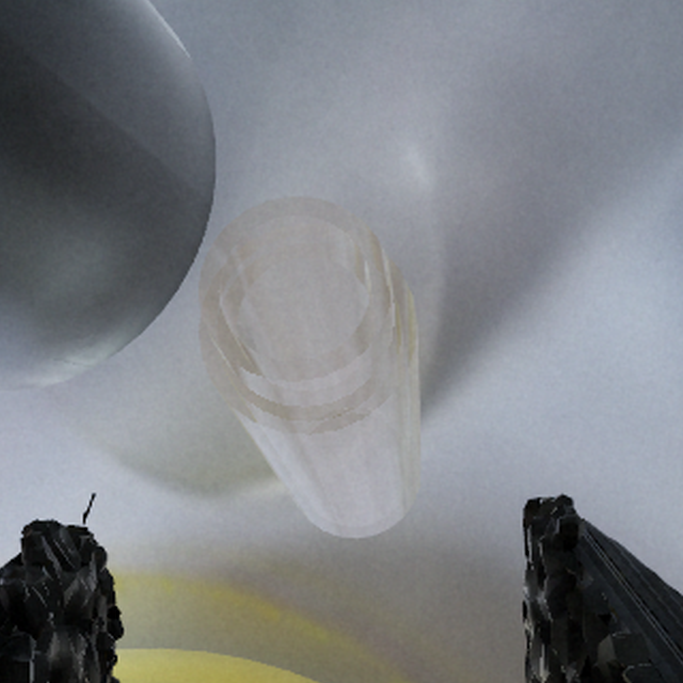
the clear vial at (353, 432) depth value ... 10 cm
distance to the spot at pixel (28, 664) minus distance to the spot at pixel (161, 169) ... -7 cm
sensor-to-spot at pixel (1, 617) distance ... 8 cm
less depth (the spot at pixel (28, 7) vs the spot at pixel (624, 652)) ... the spot at pixel (624, 652)
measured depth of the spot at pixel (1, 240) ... 11 cm
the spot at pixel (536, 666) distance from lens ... 10 cm
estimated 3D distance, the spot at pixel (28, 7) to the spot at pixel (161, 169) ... 4 cm
